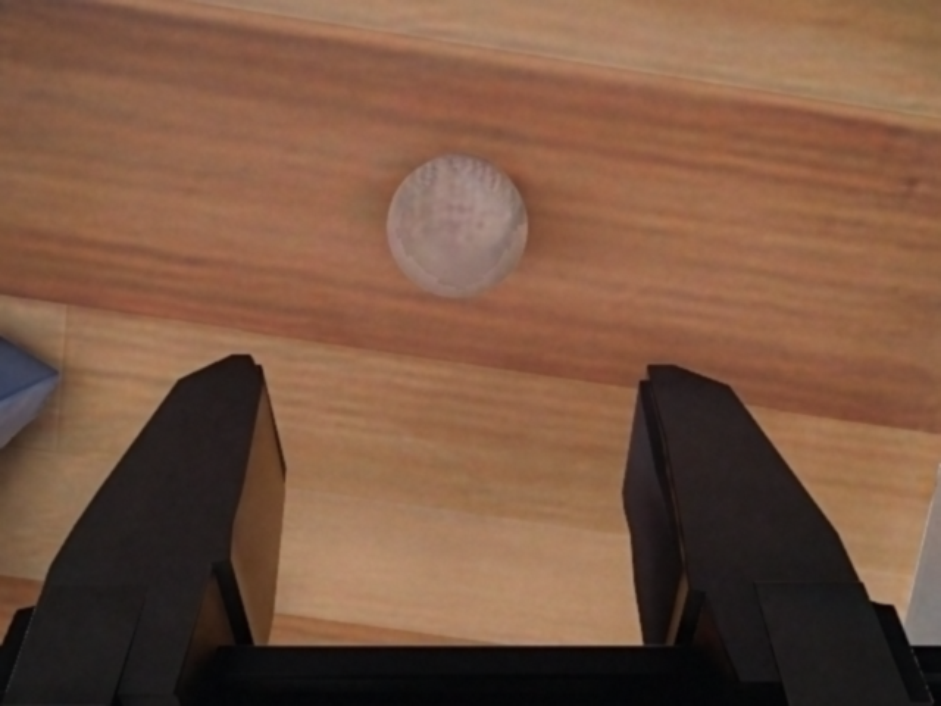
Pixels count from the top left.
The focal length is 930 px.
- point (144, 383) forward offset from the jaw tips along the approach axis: 2 in
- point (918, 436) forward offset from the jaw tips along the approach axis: 2 in
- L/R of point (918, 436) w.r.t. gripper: right
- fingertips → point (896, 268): 4 in
